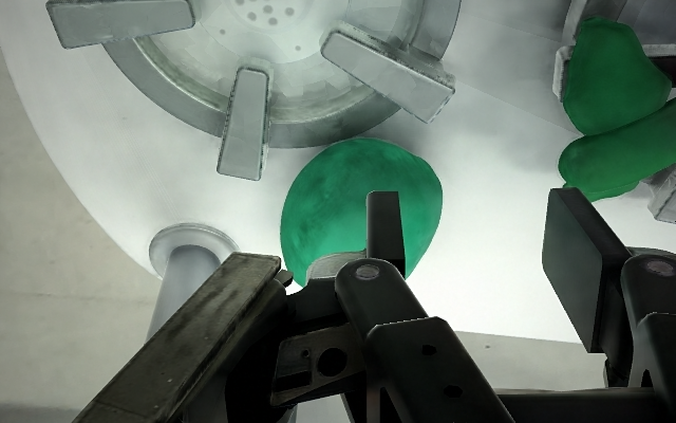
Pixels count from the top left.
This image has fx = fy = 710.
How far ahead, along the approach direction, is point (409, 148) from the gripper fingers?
roughly 0.119 meters
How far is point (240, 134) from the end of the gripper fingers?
roughly 0.114 meters
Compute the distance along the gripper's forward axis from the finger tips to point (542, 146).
roughly 0.116 meters
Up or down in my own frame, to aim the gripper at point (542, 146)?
down
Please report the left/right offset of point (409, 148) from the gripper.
left: 0.004 meters
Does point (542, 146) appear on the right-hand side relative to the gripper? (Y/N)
Y
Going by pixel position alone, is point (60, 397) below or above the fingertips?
below
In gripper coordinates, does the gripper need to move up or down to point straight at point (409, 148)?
down
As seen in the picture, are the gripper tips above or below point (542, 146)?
below
